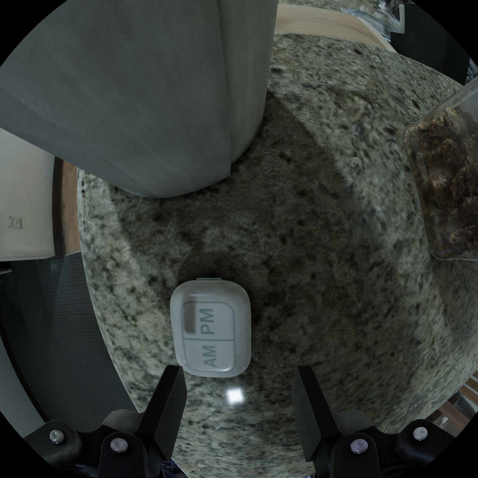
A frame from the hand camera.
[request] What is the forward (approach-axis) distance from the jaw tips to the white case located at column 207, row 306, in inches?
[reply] 1.0in.
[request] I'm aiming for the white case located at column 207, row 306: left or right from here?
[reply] Left.
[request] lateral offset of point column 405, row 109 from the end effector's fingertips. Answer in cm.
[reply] 16.0cm right.
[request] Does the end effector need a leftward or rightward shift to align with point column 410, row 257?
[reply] Right.
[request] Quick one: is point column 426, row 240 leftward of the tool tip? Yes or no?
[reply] No.
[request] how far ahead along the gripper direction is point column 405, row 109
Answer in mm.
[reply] 63mm.
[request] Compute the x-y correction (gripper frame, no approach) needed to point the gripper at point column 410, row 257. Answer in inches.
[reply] 5.1in right and 1.7in up.
